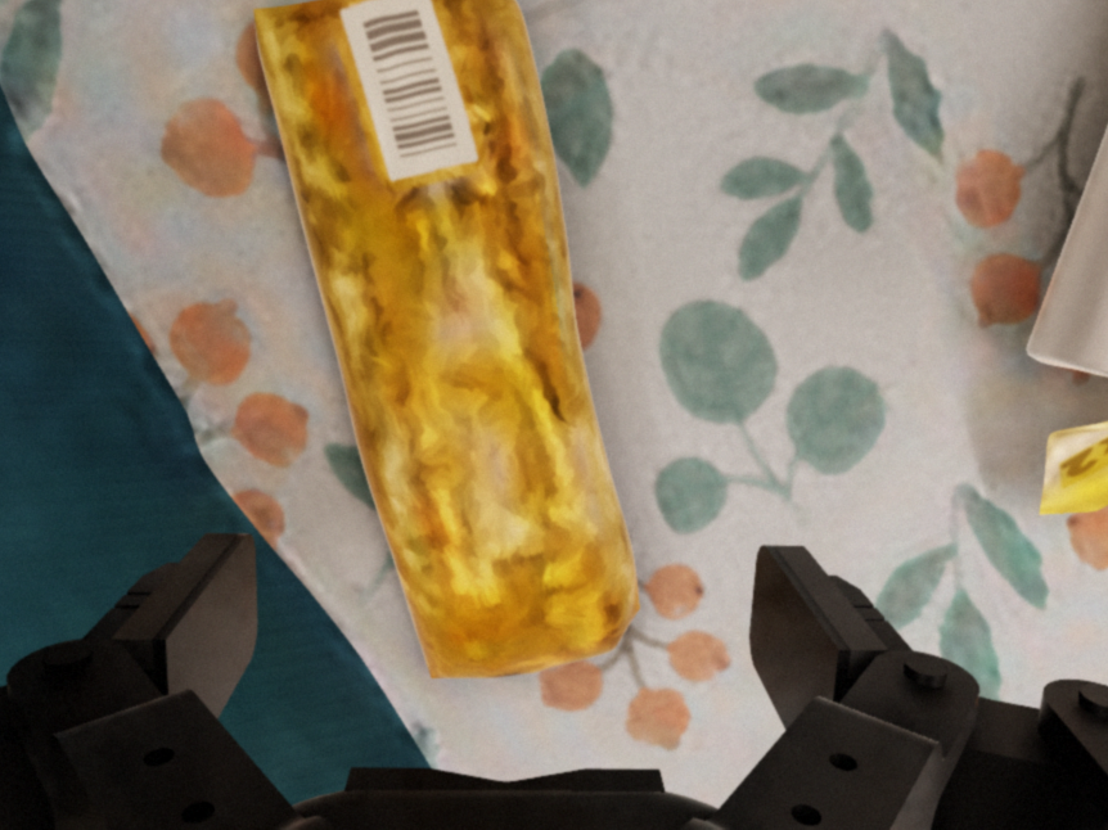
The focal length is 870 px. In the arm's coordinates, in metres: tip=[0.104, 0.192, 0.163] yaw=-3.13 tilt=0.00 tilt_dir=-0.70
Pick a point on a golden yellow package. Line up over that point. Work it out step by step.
Golden yellow package: pixel (464, 266)
Going straight down, the gripper lands at: (510, 460)
Error right in the picture ≈ -0.013 m
Error up in the picture ≈ 0.048 m
Picture right, in the arm's axes = (cos(yaw), sin(yaw)) = (cos(-3.13), sin(-3.13)) = (-1.000, -0.012)
Picture up, in the arm's axes = (-sin(yaw), cos(yaw)) = (0.012, -1.000)
Move = error right × picture right + error up × picture up = -0.013 × (-1.000, -0.012) + 0.048 × (0.012, -1.000) = (0.014, -0.048) m
Goal = tip + move = (0.104, 0.192) + (0.014, -0.048) = (0.118, 0.144) m
Distance to move = √(0.014² + (-0.048)²) = 0.050 m
Lined up already (within 0.02 m)? 0.050 ≥ 0.02, so no
